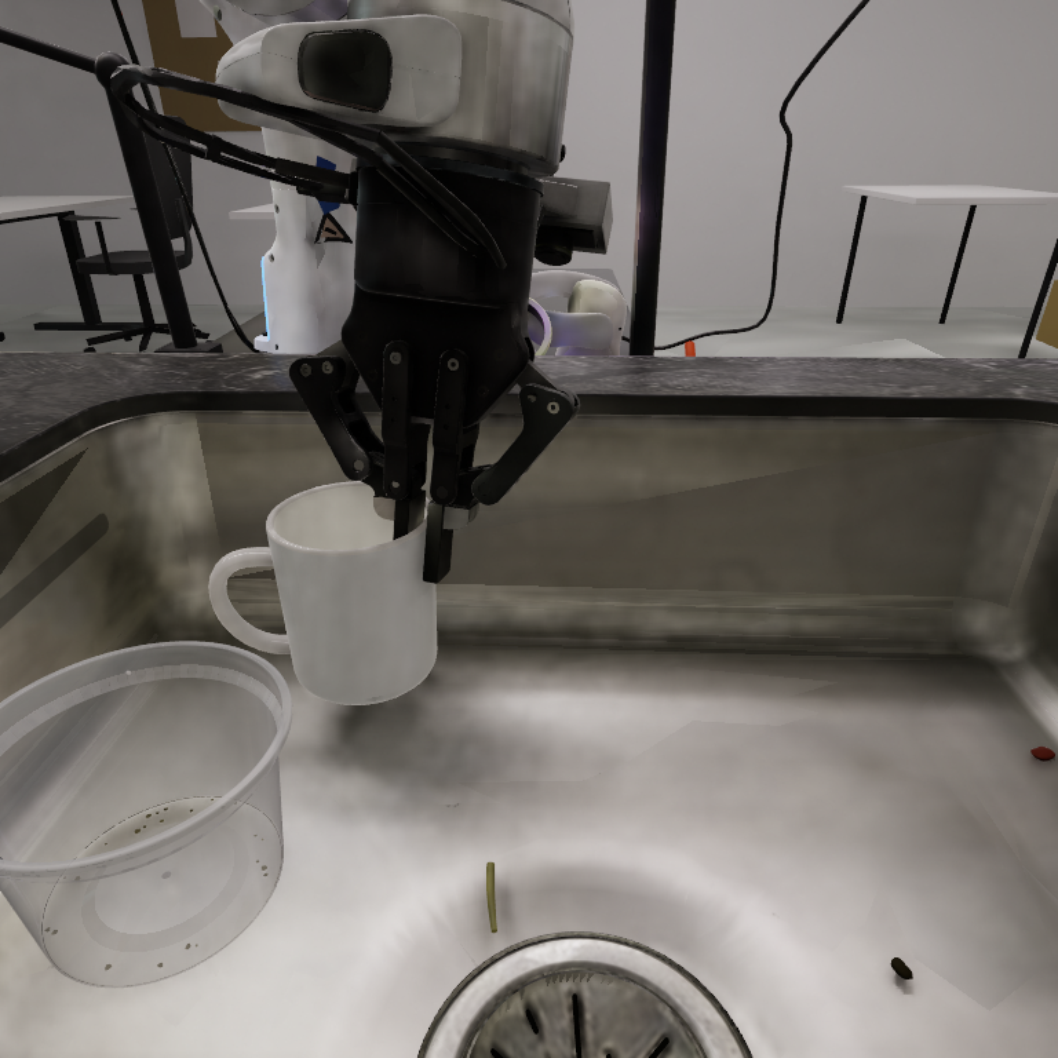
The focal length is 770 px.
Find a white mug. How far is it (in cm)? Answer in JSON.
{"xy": [335, 619], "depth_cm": 34.7}
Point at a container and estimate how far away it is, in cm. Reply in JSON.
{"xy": [189, 803], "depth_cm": 34.9}
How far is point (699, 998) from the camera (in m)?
0.280
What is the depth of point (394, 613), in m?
0.354
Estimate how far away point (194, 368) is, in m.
0.478
